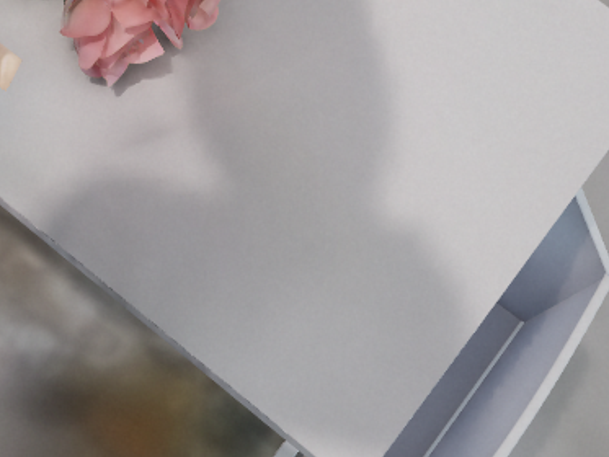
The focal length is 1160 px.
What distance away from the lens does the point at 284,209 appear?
74.1cm

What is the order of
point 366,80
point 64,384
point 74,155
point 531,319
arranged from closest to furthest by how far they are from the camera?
point 74,155
point 366,80
point 531,319
point 64,384

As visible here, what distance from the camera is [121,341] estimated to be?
4.769 feet

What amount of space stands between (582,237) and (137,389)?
638mm

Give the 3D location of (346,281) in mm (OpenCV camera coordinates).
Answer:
(27, 33, 732)

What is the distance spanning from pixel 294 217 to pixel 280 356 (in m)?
0.092

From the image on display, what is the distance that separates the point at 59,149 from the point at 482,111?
0.936 ft

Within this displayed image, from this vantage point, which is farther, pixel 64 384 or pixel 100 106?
pixel 64 384

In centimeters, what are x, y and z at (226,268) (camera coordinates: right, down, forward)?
(-4.9, 2.5, 71.9)

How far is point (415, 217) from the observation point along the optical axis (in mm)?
756

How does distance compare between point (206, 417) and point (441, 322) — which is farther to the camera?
point (206, 417)

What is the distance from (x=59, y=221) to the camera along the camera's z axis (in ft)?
2.327

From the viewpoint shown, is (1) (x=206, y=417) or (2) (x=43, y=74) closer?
(2) (x=43, y=74)

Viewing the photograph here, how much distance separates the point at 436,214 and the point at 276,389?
0.160 m

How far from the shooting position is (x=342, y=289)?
2.392 ft

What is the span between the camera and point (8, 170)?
71.4 cm

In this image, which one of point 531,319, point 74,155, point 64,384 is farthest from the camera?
point 64,384

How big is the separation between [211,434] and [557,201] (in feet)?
2.507

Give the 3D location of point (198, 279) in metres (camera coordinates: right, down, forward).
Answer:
(-0.066, 0.032, 0.713)

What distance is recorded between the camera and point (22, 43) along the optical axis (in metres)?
0.746

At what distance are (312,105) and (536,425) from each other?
34.37 inches

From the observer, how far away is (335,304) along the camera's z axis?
28.54 inches

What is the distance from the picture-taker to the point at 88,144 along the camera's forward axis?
2.397 feet
